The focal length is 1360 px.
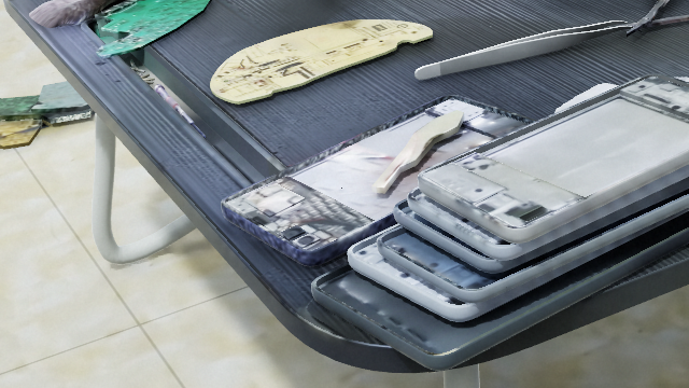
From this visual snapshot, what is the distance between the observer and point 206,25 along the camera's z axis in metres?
0.851

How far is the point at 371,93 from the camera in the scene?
731 millimetres

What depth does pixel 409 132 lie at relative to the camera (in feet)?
2.204

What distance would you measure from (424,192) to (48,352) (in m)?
0.551

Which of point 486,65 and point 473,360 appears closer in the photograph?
point 473,360

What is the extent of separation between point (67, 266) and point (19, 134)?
283 millimetres

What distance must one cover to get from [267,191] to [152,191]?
0.626 m

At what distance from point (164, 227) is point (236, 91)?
0.405 m

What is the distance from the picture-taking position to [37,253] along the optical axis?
115.9cm

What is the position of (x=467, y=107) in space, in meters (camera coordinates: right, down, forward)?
(0.062, -0.043, 0.683)

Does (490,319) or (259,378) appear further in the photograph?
(259,378)

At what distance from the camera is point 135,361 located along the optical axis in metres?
1.000

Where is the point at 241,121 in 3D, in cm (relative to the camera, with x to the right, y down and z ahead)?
(-5.4, -3.8, 71.9)

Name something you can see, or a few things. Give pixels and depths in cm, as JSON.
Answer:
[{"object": "silver tweezers", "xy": [563, 39], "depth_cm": 74.7}, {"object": "beige plastic scraper", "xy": [448, 128], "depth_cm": 65.5}]

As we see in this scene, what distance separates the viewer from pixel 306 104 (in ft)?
2.391

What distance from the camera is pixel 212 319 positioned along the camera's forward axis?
1.038 m

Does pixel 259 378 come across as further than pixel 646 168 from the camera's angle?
Yes

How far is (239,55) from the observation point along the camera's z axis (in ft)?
2.592
